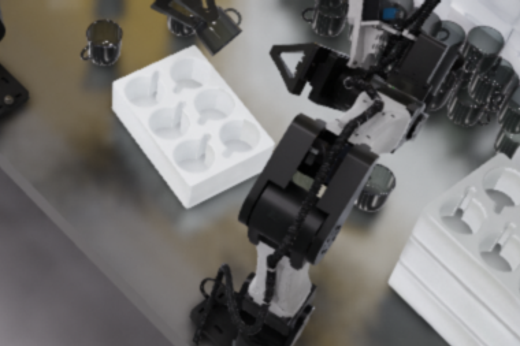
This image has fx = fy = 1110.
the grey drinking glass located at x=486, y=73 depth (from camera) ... 1.6m
